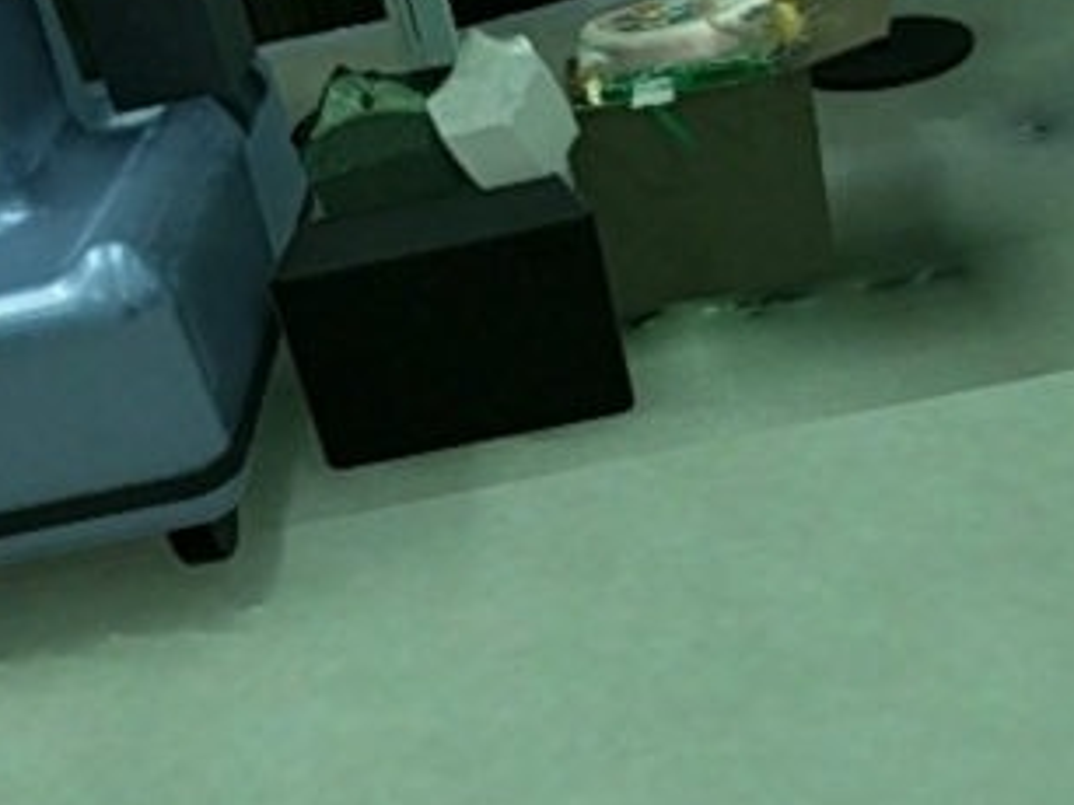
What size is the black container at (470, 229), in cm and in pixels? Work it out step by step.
Actual span: about 43.7 cm
Opposite edges: (395, 74), (472, 444)
Span in the image = sqrt((472 - 395)^2 + (444 - 74)^2) = 378 px
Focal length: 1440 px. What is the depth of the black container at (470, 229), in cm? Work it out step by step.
Depth = focal length * actual span / span in the image = 1440 * 43.7 / 378 = 166.5 cm
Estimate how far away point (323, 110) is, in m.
1.673
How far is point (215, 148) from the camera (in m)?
1.558
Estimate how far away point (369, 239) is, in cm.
155.3
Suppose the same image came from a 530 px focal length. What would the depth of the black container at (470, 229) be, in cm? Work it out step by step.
Depth = focal length * actual span / span in the image = 530 * 43.7 / 378 = 61.3 cm
